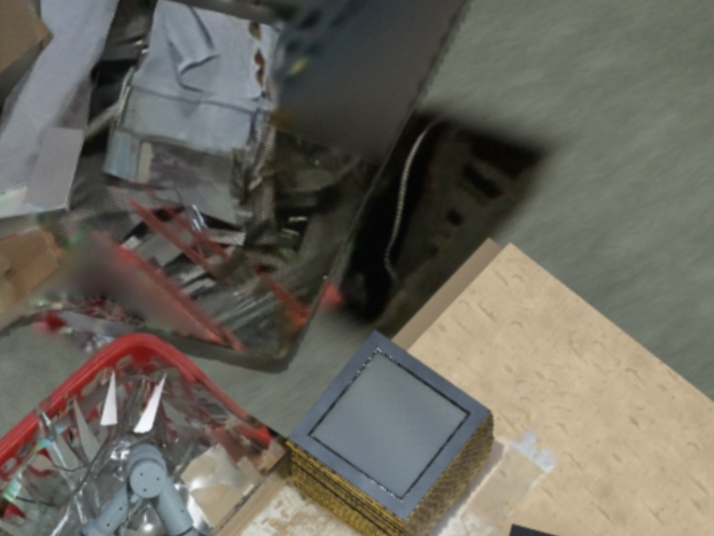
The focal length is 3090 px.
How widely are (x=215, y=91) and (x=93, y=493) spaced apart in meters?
1.088

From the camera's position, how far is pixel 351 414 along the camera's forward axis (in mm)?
4426

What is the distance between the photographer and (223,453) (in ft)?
16.036

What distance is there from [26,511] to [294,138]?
1.104 metres

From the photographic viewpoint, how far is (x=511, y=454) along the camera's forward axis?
465.3cm

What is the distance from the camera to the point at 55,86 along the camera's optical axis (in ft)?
18.573

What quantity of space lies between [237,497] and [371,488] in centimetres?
52.8

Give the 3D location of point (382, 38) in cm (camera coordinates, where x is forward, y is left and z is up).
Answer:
(574.5, -4.7, 42.6)

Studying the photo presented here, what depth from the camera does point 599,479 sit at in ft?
15.223

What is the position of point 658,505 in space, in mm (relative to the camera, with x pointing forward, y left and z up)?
(4625, -451, -356)

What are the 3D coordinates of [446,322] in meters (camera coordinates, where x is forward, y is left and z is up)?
(4.737, -0.137, -0.083)

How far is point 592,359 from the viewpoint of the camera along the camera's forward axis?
185.66 inches

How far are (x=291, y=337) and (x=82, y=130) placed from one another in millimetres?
542

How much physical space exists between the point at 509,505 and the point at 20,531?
0.796m

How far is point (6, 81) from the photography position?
566.3 cm

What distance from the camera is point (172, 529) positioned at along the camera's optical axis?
14.371 feet

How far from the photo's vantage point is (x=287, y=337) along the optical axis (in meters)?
5.527
